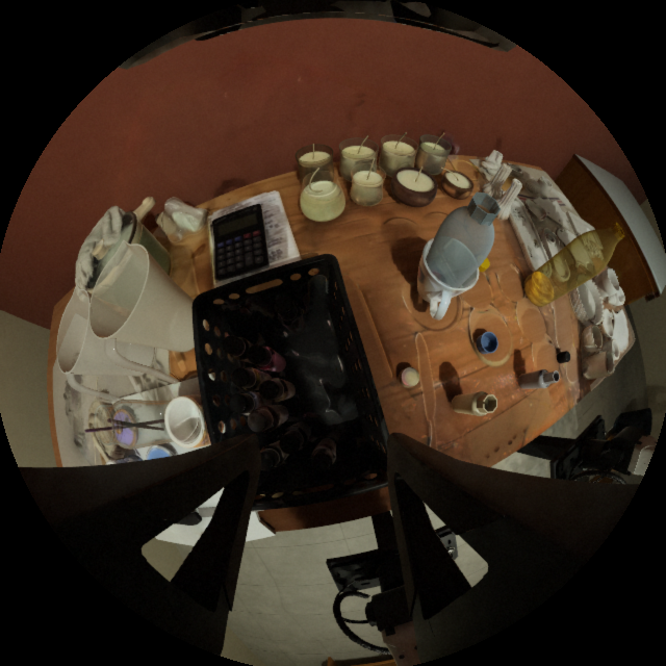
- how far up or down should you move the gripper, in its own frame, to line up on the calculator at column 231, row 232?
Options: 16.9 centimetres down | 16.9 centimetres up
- 16.9 centimetres up
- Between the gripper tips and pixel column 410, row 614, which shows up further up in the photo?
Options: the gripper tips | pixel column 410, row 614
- the gripper tips
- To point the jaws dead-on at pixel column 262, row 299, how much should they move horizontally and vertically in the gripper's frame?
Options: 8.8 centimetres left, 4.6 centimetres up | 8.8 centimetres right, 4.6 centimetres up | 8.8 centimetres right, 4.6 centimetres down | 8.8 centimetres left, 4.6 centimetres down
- 8.8 centimetres left, 4.6 centimetres up
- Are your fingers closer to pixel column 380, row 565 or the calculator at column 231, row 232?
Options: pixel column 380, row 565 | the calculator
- pixel column 380, row 565
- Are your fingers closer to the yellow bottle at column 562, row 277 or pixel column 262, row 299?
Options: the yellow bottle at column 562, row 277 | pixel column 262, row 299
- pixel column 262, row 299
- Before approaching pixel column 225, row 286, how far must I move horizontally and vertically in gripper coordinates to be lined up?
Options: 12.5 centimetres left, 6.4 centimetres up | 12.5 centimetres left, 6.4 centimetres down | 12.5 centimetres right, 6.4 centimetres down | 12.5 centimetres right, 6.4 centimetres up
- 12.5 centimetres left, 6.4 centimetres up
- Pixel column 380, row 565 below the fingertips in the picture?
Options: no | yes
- yes
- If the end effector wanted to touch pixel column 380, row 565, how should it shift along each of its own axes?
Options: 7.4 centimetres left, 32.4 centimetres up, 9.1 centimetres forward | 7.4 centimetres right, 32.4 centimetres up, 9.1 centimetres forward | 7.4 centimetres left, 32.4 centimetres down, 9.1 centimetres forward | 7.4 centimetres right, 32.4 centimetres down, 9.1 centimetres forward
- 7.4 centimetres right, 32.4 centimetres down, 9.1 centimetres forward
